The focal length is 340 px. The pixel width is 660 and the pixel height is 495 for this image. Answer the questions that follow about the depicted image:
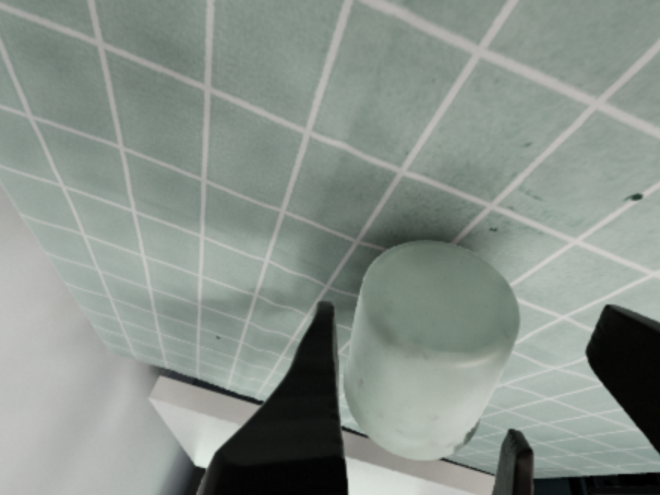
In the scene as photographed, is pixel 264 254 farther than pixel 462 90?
Yes

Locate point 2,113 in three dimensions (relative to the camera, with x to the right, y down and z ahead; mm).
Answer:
(-146, -60, 149)

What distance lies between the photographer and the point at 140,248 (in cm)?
22.0

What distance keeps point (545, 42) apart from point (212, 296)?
236 mm

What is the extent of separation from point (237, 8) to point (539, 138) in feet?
0.339

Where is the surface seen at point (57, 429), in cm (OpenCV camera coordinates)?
(-30.4, 20.1, 39.3)

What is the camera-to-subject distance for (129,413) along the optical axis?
2.093ft

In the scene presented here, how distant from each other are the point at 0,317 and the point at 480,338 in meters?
0.313

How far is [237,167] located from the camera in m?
0.146

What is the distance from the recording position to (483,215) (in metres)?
0.139

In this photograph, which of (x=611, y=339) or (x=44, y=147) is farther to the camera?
(x=44, y=147)

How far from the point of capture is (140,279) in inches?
10.06

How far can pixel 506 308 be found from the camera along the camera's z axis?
0.126 m

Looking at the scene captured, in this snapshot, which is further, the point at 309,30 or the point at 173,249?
the point at 173,249

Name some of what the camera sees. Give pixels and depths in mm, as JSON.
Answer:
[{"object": "light green cup", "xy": [425, 396], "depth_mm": 127}]

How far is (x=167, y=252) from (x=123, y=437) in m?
0.628

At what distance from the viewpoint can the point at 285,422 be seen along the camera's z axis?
6.3 centimetres

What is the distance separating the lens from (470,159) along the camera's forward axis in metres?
0.120
